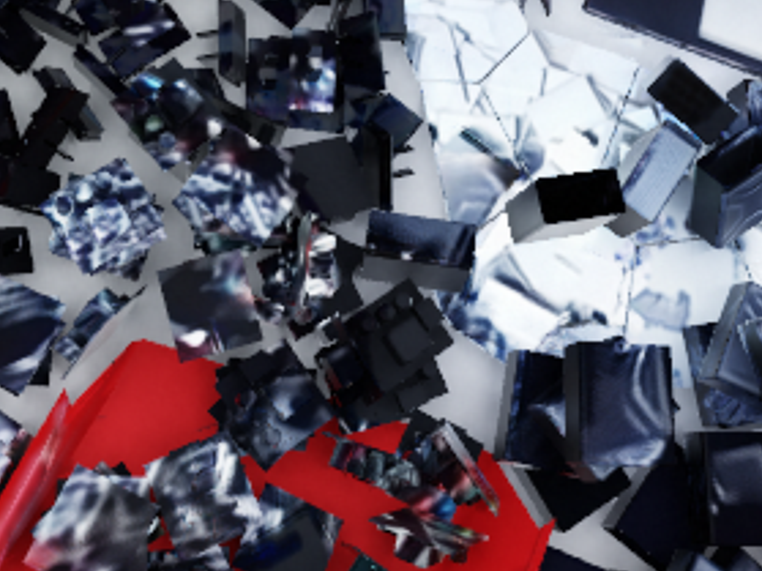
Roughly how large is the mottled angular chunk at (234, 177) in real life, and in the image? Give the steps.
Physical size: about 4.4 cm
Opposite edges: (205, 157), (286, 215)
Size in pixels = sqrt((286 - 205)^2 + (215 - 157)^2) = 100 px
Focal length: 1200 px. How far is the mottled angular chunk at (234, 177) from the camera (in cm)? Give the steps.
Distance = focal length * physical size / size in pixels = 1200 * 4.4 / 100 = 52.8 cm
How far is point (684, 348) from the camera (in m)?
0.61
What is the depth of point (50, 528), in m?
0.48
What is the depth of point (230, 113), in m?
0.58
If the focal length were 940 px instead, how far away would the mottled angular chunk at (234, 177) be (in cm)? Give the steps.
Distance = focal length * physical size / size in pixels = 940 * 4.4 / 100 = 41.4 cm
